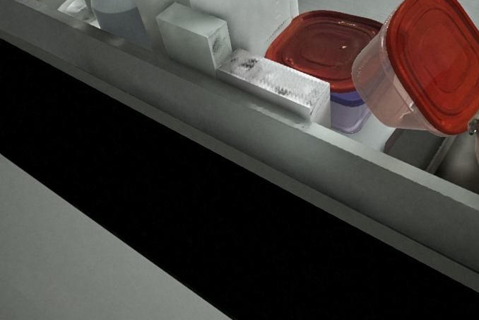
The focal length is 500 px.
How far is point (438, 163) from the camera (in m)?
0.582
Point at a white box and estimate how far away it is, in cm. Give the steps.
Pixel: (299, 92)
Opposite edges: (225, 60), (330, 106)
Size in pixels = sqrt((330 - 225)**2 + (106 - 60)**2) = 115 px
Actual size ~ 14.8 cm
Depth = focal length * actual size / size in pixels = 500 * 14.8 / 115 = 64.3 cm
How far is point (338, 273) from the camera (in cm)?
80.6
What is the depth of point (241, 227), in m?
0.933
